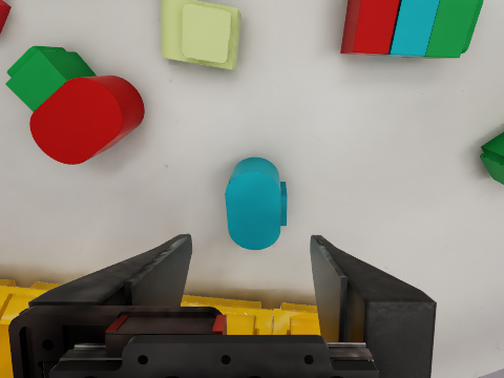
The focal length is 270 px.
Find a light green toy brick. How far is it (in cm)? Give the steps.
Location: (217, 23)
Endpoints: (160, 26), (239, 39)
Span in the image = √((239 − 160)² + (39 − 26)²) = 80 px
True span ≈ 4.6 cm
Distance = focal length × true span / span in the image = 270 × 4.6 / 80 = 15.5 cm
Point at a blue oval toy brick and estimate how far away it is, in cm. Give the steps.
Location: (259, 219)
Endpoints: (256, 157), (256, 249)
Span in the image = 249 − 157 = 92 px
True span ≈ 6.9 cm
Distance = focal length × true span / span in the image = 270 × 6.9 / 92 = 20.2 cm
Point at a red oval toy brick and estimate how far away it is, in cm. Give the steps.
Location: (84, 124)
Endpoints: (42, 151), (129, 83)
Span in the image = √((129 − 42)² + (151 − 83)²) = 110 px
True span ≈ 7.0 cm
Distance = focal length × true span / span in the image = 270 × 7.0 / 110 = 17.2 cm
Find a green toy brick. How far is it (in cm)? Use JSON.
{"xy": [45, 80], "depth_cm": 15.4}
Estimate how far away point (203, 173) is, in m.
0.213
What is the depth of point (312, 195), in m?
0.220
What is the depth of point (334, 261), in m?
0.116
